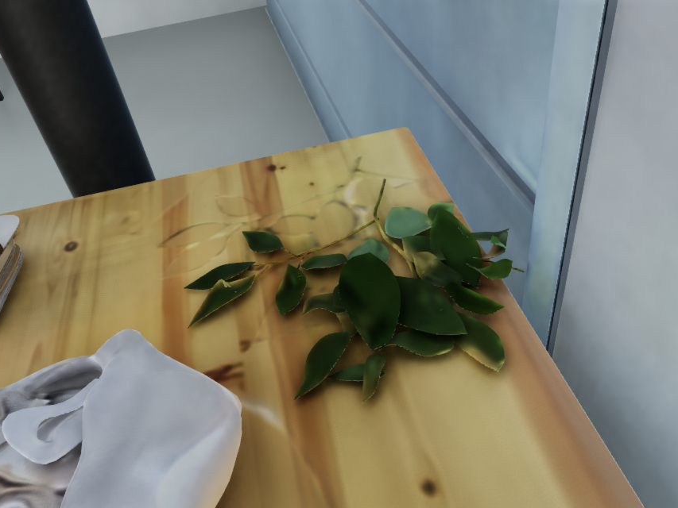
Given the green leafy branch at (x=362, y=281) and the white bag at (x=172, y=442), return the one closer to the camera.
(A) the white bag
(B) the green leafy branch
A

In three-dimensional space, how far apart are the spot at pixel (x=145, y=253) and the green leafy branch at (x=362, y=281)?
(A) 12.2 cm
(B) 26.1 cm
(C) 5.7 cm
B

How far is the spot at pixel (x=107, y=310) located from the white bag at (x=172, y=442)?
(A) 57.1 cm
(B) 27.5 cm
B

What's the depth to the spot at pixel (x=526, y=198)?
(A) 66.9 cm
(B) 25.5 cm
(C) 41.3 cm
A

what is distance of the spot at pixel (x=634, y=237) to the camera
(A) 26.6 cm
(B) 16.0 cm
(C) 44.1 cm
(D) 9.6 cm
C

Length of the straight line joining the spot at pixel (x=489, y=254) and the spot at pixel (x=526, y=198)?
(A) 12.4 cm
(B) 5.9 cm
A

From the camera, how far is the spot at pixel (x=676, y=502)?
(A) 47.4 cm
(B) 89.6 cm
A

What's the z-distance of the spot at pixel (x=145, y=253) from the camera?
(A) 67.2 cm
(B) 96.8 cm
A

